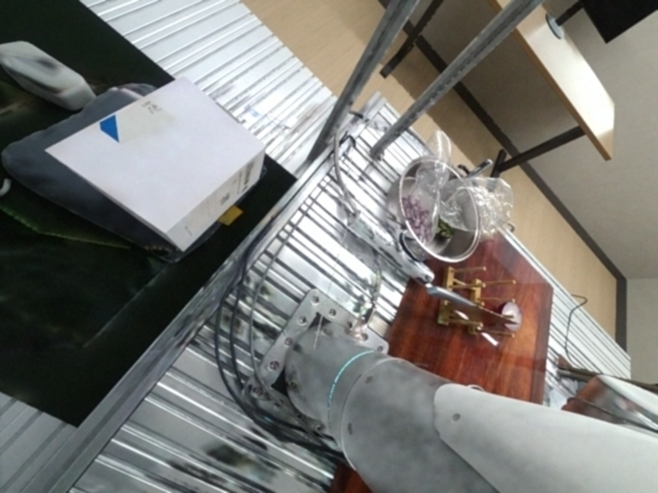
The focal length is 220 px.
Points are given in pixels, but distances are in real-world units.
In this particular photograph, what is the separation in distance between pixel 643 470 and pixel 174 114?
538 mm

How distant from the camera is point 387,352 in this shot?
0.487 m

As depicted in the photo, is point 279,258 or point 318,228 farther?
point 318,228

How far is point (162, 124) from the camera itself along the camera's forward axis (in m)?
0.335

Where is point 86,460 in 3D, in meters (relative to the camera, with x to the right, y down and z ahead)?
(-0.325, 0.287, 0.296)

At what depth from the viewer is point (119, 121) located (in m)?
0.314

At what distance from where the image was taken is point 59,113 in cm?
43.4

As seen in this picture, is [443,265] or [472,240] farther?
[443,265]

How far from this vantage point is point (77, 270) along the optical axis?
401 millimetres

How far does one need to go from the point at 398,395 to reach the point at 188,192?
0.371 meters

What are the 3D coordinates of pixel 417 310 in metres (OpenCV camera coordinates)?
(0.224, 0.161, 0.560)

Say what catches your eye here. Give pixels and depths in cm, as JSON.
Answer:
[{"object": "wooden rack", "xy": [475, 291], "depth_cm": 63.4}, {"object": "white cardboard box", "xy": [183, 141], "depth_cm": 34.2}, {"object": "knife", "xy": [476, 314], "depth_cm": 57.0}, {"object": "clear plastic bag", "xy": [428, 179], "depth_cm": 52.0}, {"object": "whitish block", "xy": [50, 77], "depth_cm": 40.0}]

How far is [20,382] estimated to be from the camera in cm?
35.1

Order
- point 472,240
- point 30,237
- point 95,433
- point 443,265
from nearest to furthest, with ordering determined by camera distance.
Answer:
point 95,433 → point 30,237 → point 472,240 → point 443,265

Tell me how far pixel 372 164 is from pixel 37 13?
771mm

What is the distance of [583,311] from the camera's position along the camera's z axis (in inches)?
34.71

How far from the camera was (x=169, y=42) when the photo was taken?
21.46 inches

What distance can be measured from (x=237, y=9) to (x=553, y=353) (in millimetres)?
1467
